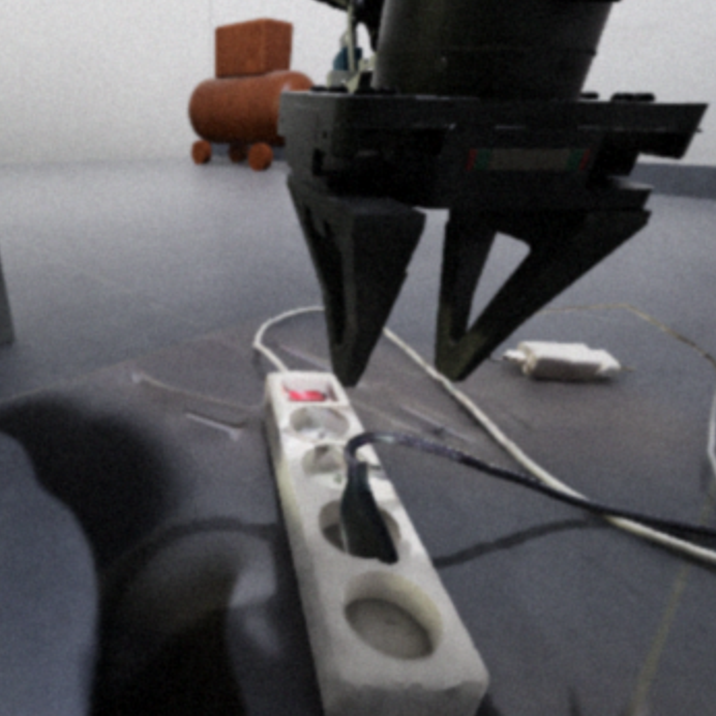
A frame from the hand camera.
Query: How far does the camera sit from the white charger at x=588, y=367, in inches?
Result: About 20.6 in.
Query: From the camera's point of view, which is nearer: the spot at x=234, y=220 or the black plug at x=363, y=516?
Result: That's the black plug at x=363, y=516.
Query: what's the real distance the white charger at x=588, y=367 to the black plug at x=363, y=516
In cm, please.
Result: Straight line: 35.7 cm.
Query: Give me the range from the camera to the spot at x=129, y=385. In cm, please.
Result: That's 37.8 cm.
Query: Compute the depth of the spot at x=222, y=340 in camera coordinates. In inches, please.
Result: Maybe 19.4 in.
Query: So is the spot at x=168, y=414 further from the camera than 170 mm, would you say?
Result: yes
